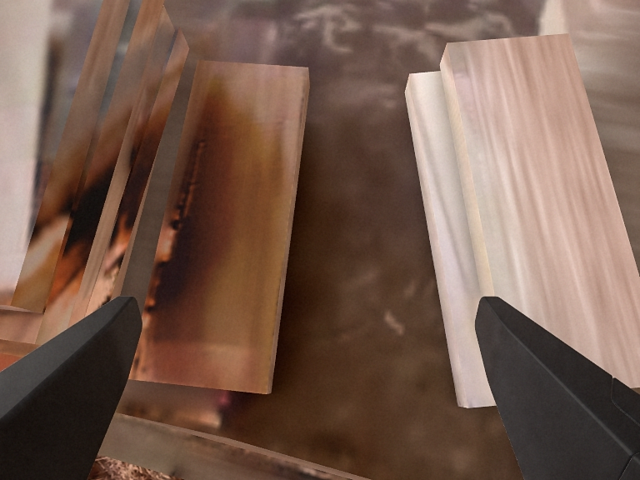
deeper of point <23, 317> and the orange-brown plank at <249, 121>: orange-brown plank at <249, 121>
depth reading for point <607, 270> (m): 0.224
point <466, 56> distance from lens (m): 0.264
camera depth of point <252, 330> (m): 0.239
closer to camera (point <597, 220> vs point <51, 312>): point <51, 312>
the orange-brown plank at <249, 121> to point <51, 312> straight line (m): 0.152
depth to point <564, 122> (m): 0.249
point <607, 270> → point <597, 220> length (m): 0.026
